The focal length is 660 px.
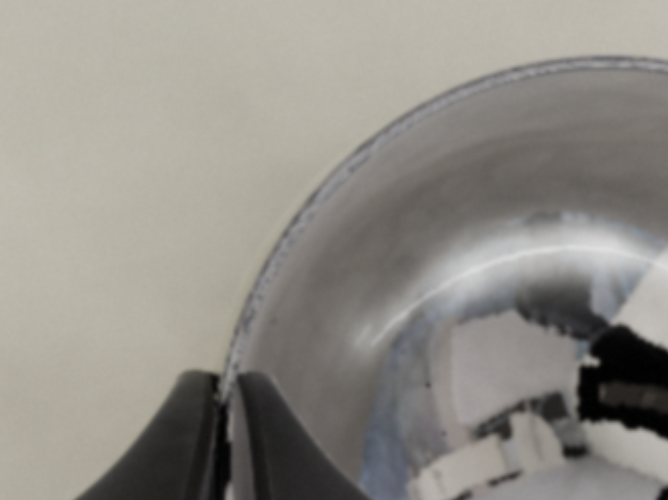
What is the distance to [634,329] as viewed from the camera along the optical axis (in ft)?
0.575

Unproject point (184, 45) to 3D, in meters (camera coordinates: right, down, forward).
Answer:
(-0.049, -0.067, 0.206)

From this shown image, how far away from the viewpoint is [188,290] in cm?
20.6

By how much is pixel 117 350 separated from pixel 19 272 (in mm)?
39

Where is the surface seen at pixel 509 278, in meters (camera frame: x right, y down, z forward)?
(0.042, 0.006, 0.173)

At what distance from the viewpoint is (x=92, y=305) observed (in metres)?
0.198

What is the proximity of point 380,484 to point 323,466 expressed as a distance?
0.083 metres

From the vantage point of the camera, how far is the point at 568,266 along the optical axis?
17.2cm

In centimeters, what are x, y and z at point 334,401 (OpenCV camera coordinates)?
(-0.1, 3.5, 15.9)

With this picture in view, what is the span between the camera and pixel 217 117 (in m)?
0.209

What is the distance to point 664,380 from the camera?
0.175 m

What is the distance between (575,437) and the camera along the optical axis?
0.586 ft

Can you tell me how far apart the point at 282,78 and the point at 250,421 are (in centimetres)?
14.3

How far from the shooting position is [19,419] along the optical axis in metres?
0.192

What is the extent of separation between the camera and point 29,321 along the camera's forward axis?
0.635 ft

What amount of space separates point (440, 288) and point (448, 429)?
3.5 cm

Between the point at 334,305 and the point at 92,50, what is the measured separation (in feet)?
0.386
